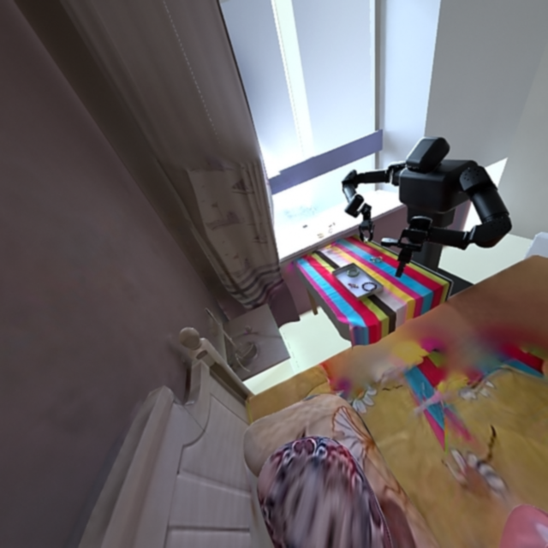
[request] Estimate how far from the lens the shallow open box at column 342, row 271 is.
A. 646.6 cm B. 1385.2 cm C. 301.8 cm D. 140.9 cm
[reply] D
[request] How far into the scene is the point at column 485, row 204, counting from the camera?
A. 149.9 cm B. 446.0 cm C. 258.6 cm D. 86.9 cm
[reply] D
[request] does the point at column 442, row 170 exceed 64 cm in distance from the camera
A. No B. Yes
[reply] B
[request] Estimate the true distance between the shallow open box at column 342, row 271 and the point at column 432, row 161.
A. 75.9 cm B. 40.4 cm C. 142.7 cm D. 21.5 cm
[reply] A
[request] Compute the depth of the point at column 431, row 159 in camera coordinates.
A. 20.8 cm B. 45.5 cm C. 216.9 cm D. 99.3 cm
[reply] D
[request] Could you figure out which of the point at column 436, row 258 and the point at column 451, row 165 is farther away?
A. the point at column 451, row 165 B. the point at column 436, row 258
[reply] B
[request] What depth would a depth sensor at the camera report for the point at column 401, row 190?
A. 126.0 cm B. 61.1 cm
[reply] A
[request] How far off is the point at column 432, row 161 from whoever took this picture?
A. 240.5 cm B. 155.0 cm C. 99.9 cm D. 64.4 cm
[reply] C
